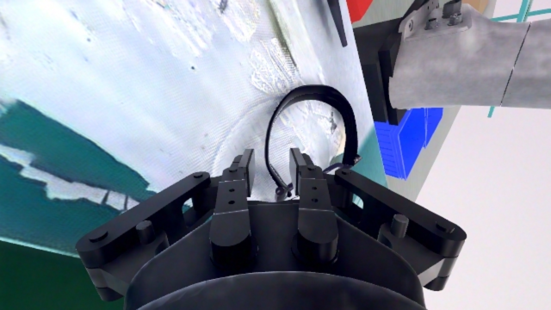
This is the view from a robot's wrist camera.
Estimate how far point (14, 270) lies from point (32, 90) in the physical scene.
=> 10.3 cm.
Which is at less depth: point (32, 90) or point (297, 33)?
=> Point (32, 90).
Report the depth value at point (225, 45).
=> 15.7 cm.
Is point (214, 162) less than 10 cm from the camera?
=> Nope.
